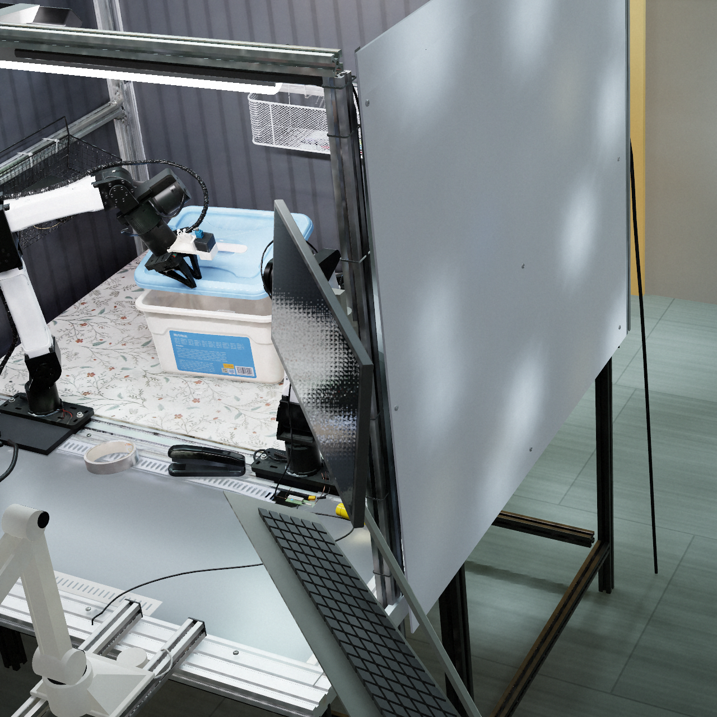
Q1. How much extra distance from the camera does the white mesh basket at pixel (303, 146) have compared with the black stapler at pixel (194, 459), in meters?
A1. 0.47 meters

Q2. How far would I have to move to get from the black stapler at pixel (194, 459) to the white mesh basket at pixel (303, 146) in a straight line, in meters?
A2. 0.82 meters

Q3. distance from camera to point (319, 91), in meters?
A3. 3.28 meters

